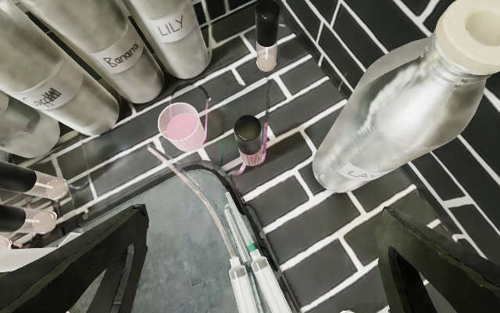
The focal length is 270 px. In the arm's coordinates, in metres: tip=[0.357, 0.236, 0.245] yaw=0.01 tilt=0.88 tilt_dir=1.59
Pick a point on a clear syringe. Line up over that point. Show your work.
Clear syringe: at (279, 299)
Spot straight below the gripper: (261, 231)
Error right in the image ≈ 0.017 m
Error up in the image ≈ -0.062 m
Image right, in the arm's axes = (cos(yaw), sin(yaw)) = (cos(0.01), sin(0.01)) = (1.000, 0.010)
Image up, in the arm's axes = (-sin(yaw), cos(yaw)) = (-0.010, 1.000)
Move = error right × image right + error up × image up = 0.017 × (1.000, 0.010) + (-0.062) × (-0.010, 1.000) = (0.018, -0.062) m
New position = tip + move = (0.357, 0.236) + (0.018, -0.062) = (0.375, 0.174) m
Length of the move = √(0.018² + (-0.062)²) = 0.065 m
Lined up before moving (within 0.02 m)? 0.065 ≥ 0.02, so no
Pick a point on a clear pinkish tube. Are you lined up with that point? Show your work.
Clear pinkish tube: at (155, 153)
Spot straight below the gripper: (261, 231)
Error right in the image ≈ -0.126 m
Error up in the image ≈ 0.087 m
Image right, in the arm's axes = (cos(yaw), sin(yaw)) = (cos(0.01), sin(0.01)) = (1.000, 0.010)
Image up, in the arm's axes = (-sin(yaw), cos(yaw)) = (-0.010, 1.000)
Move = error right × image right + error up × image up = -0.126 × (1.000, 0.010) + 0.087 × (-0.010, 1.000) = (-0.127, 0.086) m
New position = tip + move = (0.357, 0.236) + (-0.127, 0.086) = (0.230, 0.322) m
Length of the move = √((-0.127)² + 0.086²) = 0.153 m
Lined up (within 0.02 m)? 0.153 ≥ 0.02, so no
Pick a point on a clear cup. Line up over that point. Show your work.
Clear cup: at (181, 124)
Spot straight below the gripper: (261, 231)
Error right in the image ≈ -0.092 m
Error up in the image ≈ 0.118 m
Image right, in the arm's axes = (cos(yaw), sin(yaw)) = (cos(0.01), sin(0.01)) = (1.000, 0.010)
Image up, in the arm's axes = (-sin(yaw), cos(yaw)) = (-0.010, 1.000)
Move = error right × image right + error up × image up = -0.092 × (1.000, 0.010) + 0.118 × (-0.010, 1.000) = (-0.093, 0.117) m
New position = tip + move = (0.357, 0.236) + (-0.093, 0.117) = (0.264, 0.353) m
Length of the move = √((-0.093)² + 0.117²) = 0.149 m
Lined up before moving (within 0.02 m)? 0.149 ≥ 0.02, so no
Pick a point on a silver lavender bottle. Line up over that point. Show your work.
Silver lavender bottle: at (438, 106)
Spot straight below the gripper: (261, 231)
Error right in the image ≈ 0.085 m
Error up in the image ≈ 0.054 m
Image right, in the arm's axes = (cos(yaw), sin(yaw)) = (cos(0.01), sin(0.01)) = (1.000, 0.010)
Image up, in the arm's axes = (-sin(yaw), cos(yaw)) = (-0.010, 1.000)
Move = error right × image right + error up × image up = 0.085 × (1.000, 0.010) + 0.054 × (-0.010, 1.000) = (0.084, 0.055) m
New position = tip + move = (0.357, 0.236) + (0.084, 0.055) = (0.441, 0.291) m
Length of the move = √(0.084² + 0.055²) = 0.100 m
Lined up before moving (within 0.02 m)? 0.100 ≥ 0.02, so no
